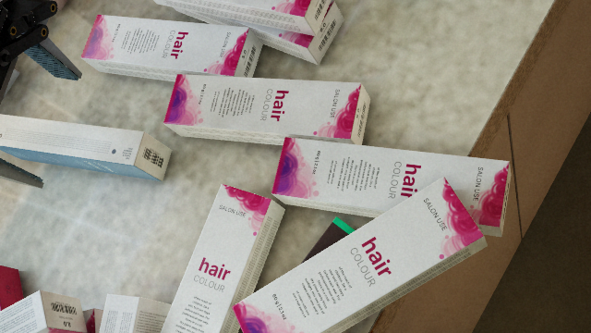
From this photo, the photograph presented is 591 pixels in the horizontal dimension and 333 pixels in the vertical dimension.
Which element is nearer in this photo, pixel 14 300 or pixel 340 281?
pixel 340 281

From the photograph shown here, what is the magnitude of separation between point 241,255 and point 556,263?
956 millimetres

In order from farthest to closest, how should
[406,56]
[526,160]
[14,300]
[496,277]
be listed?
[496,277] → [526,160] → [14,300] → [406,56]

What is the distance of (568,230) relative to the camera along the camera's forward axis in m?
1.25

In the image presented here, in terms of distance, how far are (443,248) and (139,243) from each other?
26.4cm

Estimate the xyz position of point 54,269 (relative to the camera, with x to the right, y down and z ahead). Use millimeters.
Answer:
(-209, 90, 553)

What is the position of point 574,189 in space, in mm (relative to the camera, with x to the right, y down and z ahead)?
(558, 45, 1268)

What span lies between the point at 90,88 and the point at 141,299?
23.8cm

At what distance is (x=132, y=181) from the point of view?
1.820ft

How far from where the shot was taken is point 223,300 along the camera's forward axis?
45.6cm

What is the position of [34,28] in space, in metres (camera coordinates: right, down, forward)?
(-0.188, -0.099, 0.457)

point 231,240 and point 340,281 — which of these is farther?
point 231,240

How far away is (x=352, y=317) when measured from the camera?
0.40 m

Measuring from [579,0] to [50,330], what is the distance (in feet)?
2.00

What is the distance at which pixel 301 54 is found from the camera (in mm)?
522

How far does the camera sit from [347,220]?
0.47 m

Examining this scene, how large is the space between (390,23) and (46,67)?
0.28m

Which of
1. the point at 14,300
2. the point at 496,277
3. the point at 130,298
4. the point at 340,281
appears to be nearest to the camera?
the point at 340,281

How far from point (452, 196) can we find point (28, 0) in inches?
13.19

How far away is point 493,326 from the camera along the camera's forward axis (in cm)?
123.8

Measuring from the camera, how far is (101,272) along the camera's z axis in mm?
536

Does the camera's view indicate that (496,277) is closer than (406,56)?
No

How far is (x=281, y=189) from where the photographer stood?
469 mm
